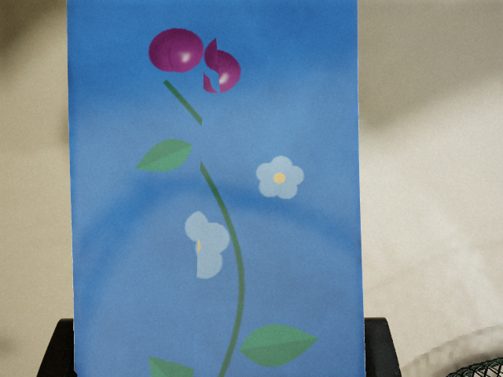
How much space is there between your fingertips and the black wire basket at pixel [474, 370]?
a) 0.34 m
b) 0.50 m
c) 0.23 m
a)
How much space is there between your fingertips and the spot at pixel [496, 52]?
a) 0.87 m
b) 1.71 m
c) 0.45 m
d) 0.23 m
d)
How much space is there between your fingertips and the spot at pixel [196, 56]?
a) 0.06 m
b) 0.03 m
c) 0.12 m
a)
How much space is there between your fingertips and the spot at pixel [276, 121]?
a) 0.03 m
b) 0.02 m
c) 0.07 m
d) 0.05 m
d)
